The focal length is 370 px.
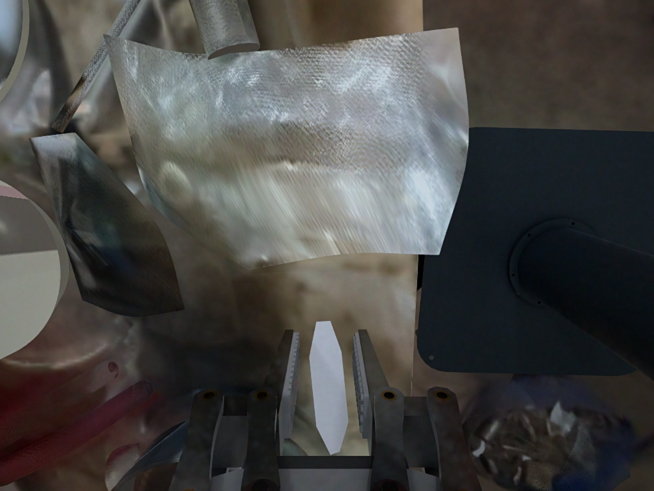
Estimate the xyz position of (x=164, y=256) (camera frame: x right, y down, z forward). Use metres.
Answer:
(-0.088, 0.006, 0.200)

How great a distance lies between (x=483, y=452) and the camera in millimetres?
1135

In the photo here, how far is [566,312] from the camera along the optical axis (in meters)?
0.619

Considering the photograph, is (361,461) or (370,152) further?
(370,152)

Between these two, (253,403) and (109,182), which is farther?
(109,182)

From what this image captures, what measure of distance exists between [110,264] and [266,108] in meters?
0.119

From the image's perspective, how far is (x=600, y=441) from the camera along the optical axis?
0.999 meters

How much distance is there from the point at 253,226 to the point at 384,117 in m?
0.082

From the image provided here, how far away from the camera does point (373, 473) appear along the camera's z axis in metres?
0.108

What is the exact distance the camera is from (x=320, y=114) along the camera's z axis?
0.145 metres

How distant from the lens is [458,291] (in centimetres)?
78.8

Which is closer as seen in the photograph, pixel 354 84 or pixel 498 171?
pixel 354 84

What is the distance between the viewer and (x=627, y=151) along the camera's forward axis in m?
0.715

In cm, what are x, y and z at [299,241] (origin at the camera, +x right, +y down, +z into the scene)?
(-1.4, -0.2, 18.7)

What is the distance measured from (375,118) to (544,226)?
0.728 m

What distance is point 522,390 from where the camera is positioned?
1086 mm

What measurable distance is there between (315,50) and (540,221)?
0.746 metres
